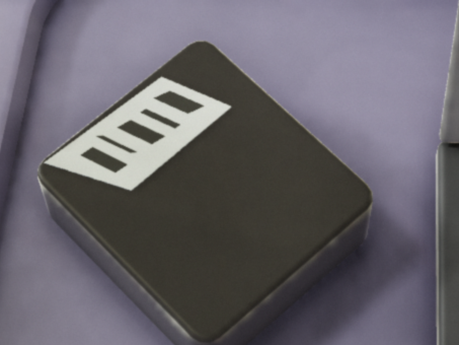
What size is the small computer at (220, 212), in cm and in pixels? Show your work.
Physical size ≈ 11.5 cm
Endpoints: (114, 103), (301, 297)
Apparent size = √((301 − 114)² + (297 − 103)²) = 269 px
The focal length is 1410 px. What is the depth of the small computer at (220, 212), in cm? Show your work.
Distance = focal length × physical size / apparent size = 1410 × 11.5 / 269 = 60.3 cm
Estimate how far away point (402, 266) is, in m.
0.61
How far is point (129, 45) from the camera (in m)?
0.66
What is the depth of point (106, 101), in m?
0.65
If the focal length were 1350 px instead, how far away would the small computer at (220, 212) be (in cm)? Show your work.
Distance = focal length × physical size / apparent size = 1350 × 11.5 / 269 = 57.7 cm
